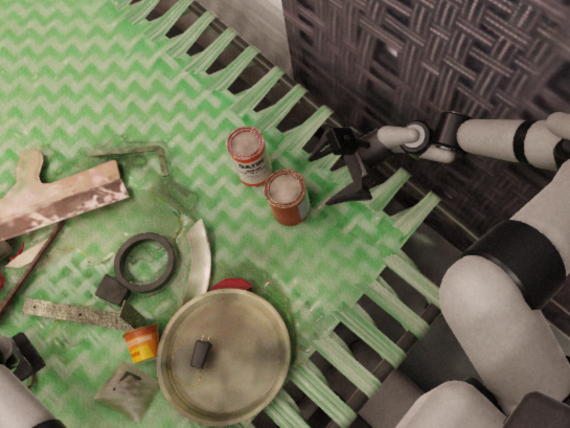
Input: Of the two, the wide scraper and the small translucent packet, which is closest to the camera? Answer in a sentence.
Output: Between the wide scraper and the small translucent packet, the one that comes first in depth is the small translucent packet.
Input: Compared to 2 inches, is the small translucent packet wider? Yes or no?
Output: yes
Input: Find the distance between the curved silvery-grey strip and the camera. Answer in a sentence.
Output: From where the picture was taken, the curved silvery-grey strip is about 41.5 inches away.
